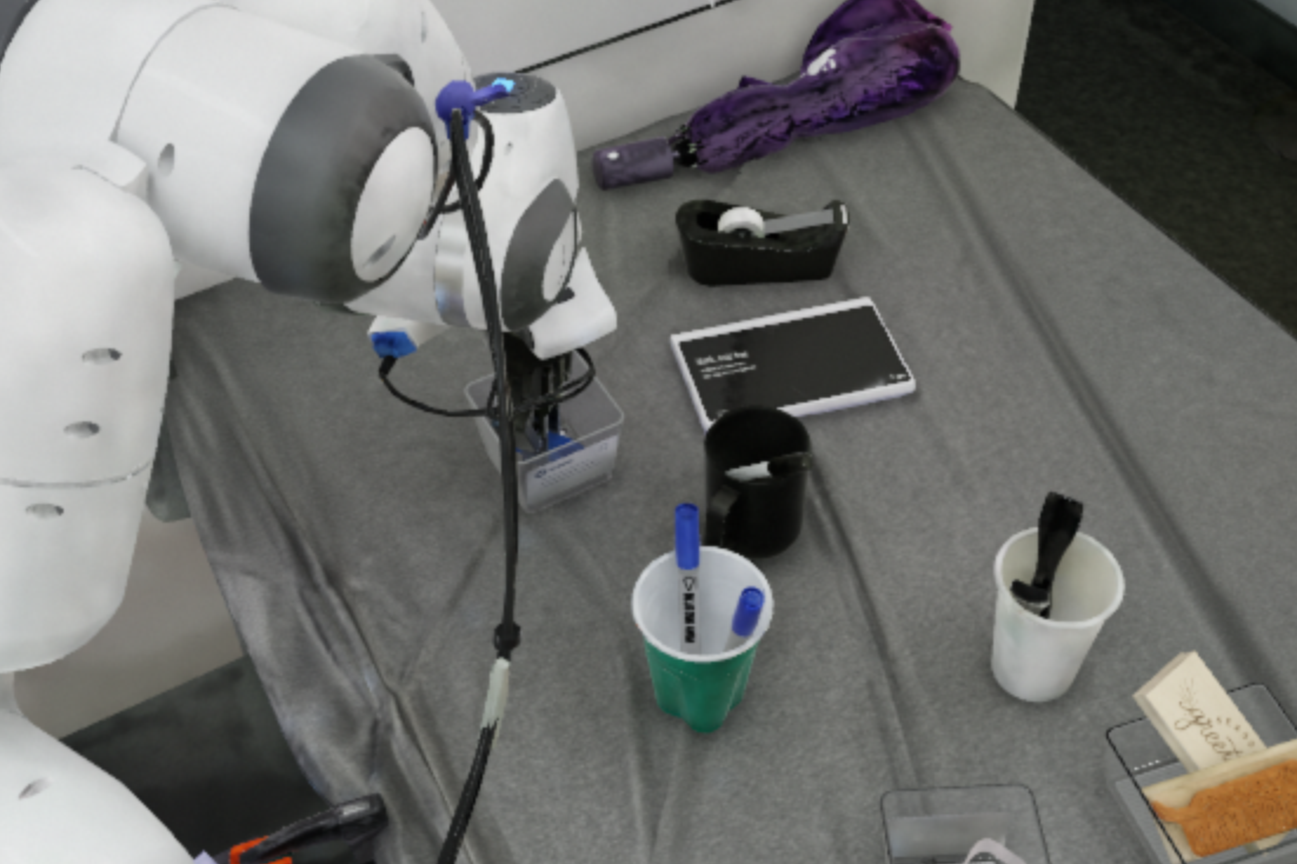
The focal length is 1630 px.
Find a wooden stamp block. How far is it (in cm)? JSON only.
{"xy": [1239, 818], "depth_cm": 108.1}
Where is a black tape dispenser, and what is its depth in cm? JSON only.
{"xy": [799, 248], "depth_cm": 150.9}
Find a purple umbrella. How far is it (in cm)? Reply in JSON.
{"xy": [893, 64], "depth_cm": 166.1}
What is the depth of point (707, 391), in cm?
141.6
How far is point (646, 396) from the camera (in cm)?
143.5
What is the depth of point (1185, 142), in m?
2.851
